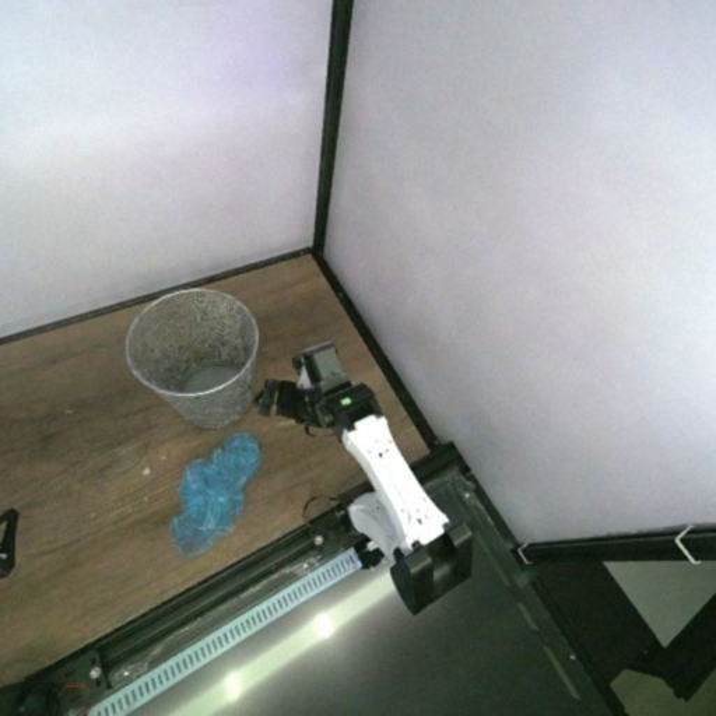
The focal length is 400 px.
Input: Can you tell if the blue trash bag at (220, 504) is more than 200 cm away from the camera?
Output: no
Input: distance from camera to the grey mesh trash bin at (231, 382)?
Output: approx. 72.0 cm
Input: Distance from camera: which is greater, the spot at (575, 383) or the spot at (632, 646)?
Output: the spot at (632, 646)
Input: Looking at this photo, would you say the spot at (575, 362) is nearer to the camera than the spot at (597, 188)?
Output: no
